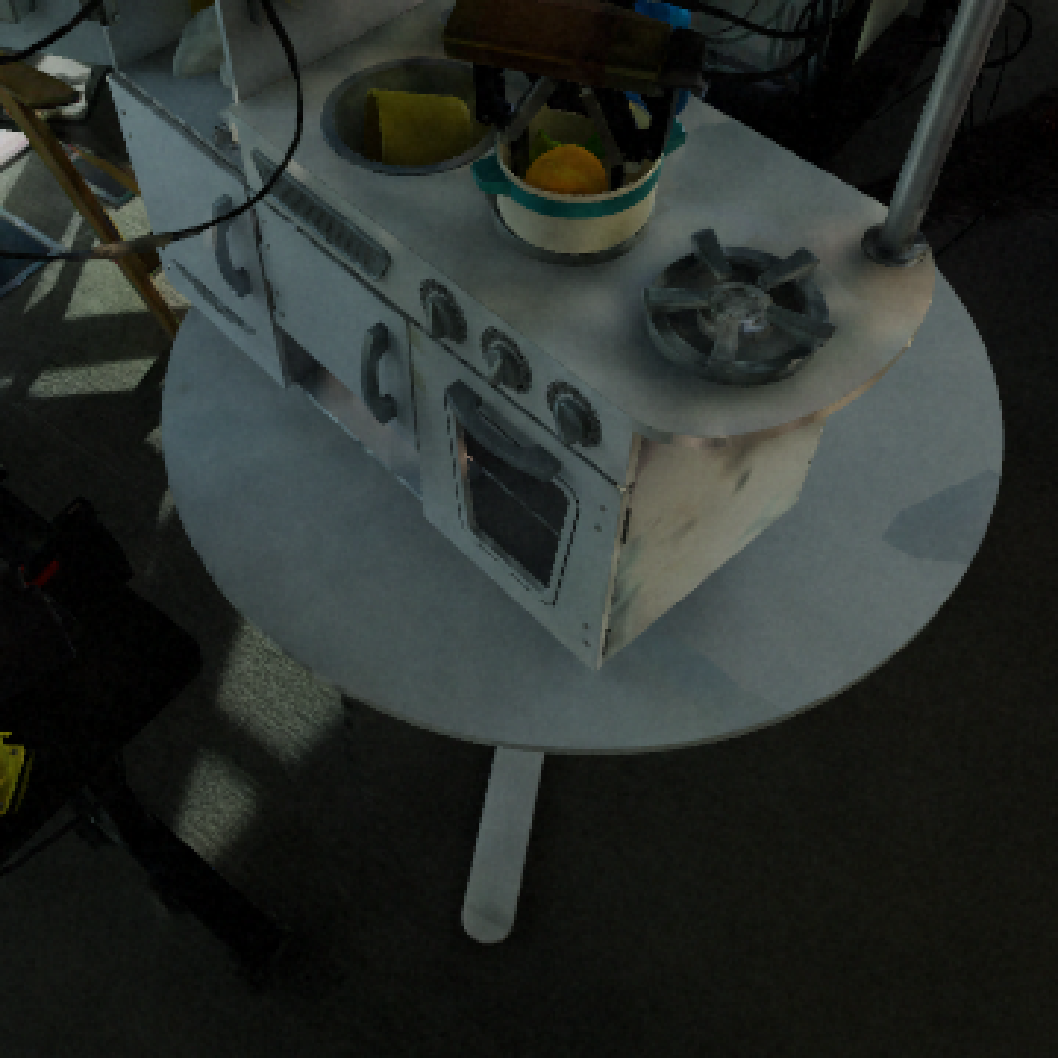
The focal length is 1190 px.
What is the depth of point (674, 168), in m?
0.982
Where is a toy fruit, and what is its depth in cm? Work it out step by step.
Pixel: (577, 174)
Edges: (532, 165), (605, 174)
Size in the image = √((605 − 532)² + (174 − 165)²) = 74 px
Real size ≈ 5.3 cm
Distance from the camera = focal length × real size / size in the image = 1190 × 5.3 / 74 = 85.2 cm
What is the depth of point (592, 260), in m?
0.921
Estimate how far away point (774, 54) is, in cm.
250.2
